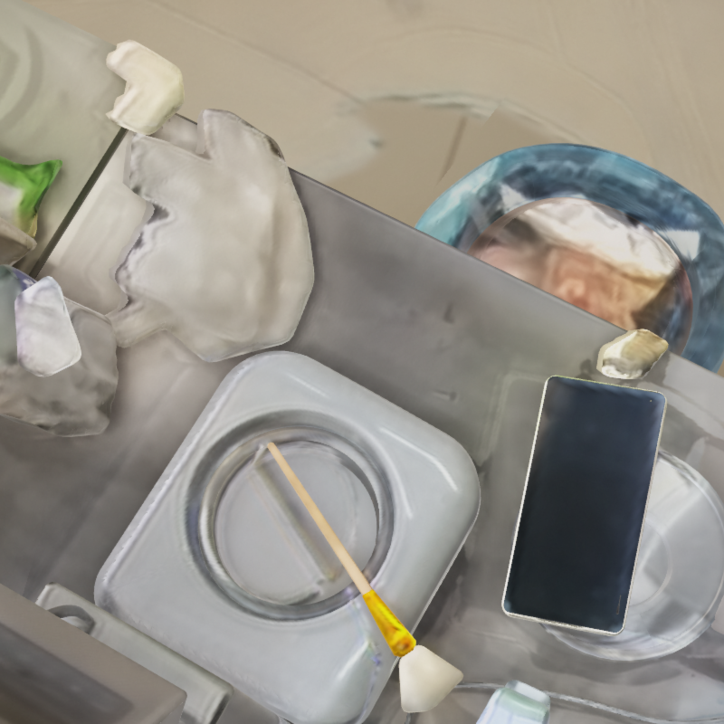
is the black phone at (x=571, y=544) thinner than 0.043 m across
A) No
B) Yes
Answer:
A
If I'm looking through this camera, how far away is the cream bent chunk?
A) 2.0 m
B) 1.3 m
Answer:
B
